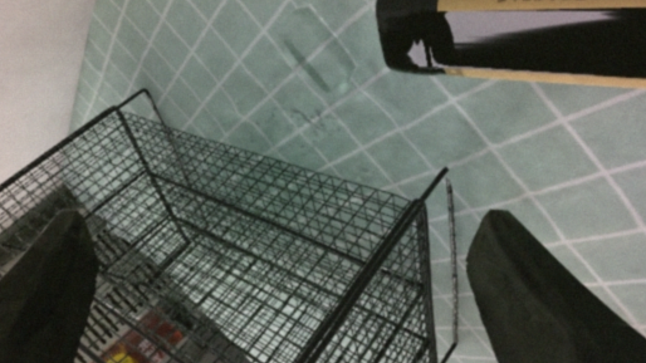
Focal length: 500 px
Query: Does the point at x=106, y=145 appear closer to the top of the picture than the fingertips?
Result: yes
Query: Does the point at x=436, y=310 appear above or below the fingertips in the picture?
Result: below
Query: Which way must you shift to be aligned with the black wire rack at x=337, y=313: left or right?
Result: right
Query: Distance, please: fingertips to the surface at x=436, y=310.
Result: 15.4 inches
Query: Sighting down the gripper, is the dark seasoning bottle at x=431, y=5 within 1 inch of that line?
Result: no
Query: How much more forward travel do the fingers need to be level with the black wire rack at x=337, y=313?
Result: 2.8 inches
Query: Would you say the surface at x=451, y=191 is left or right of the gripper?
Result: right
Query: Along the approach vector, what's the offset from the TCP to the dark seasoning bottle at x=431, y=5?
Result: 4.8 inches
